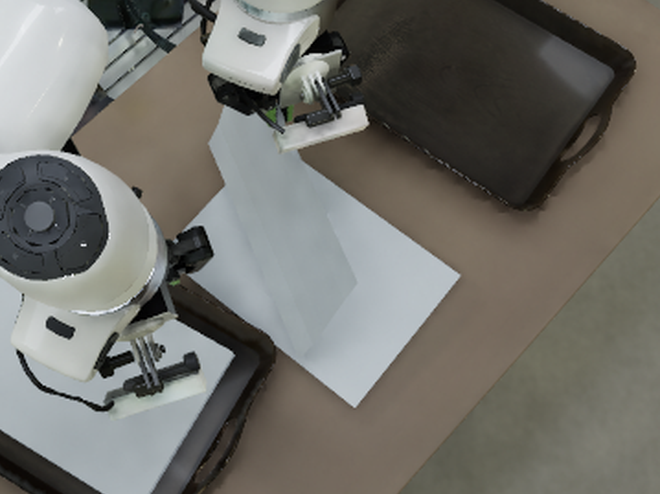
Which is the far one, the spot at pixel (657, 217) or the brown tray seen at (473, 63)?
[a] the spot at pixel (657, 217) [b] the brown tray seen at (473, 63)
a
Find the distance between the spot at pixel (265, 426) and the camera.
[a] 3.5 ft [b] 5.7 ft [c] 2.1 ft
a
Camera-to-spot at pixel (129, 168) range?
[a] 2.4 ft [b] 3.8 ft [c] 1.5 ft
b
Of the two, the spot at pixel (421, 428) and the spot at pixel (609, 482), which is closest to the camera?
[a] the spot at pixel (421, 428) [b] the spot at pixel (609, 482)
a
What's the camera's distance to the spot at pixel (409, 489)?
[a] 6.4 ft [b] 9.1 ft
a
